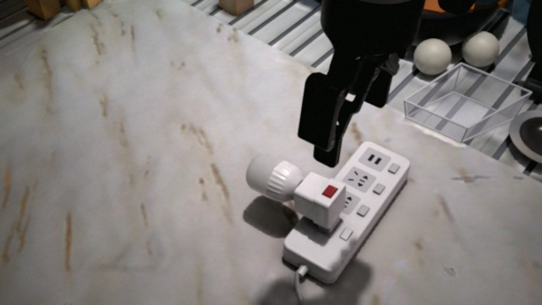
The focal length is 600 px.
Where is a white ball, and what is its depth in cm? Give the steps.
Pixel: (427, 62)
Edge pixels: (413, 56), (451, 56)
Size in pixels = 451 − 413 = 38 px
Physical size ≈ 5.7 cm
Depth = focal length × physical size ÷ size in pixels = 600 × 5.7 ÷ 38 = 90.0 cm
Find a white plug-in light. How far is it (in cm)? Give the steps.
Pixel: (327, 206)
Edge pixels: (310, 219), (329, 178)
Size in pixels = √((329 − 310)² + (219 − 178)²) = 45 px
Physical size ≈ 5.1 cm
Depth = focal length × physical size ÷ size in pixels = 600 × 5.1 ÷ 45 = 68.0 cm
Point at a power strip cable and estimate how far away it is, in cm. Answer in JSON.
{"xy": [296, 277], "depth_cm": 69.2}
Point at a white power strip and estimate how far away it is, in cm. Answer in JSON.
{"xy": [379, 164], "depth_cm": 78.7}
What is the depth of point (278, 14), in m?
1.078
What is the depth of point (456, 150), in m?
0.849
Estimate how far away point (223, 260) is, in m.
0.722
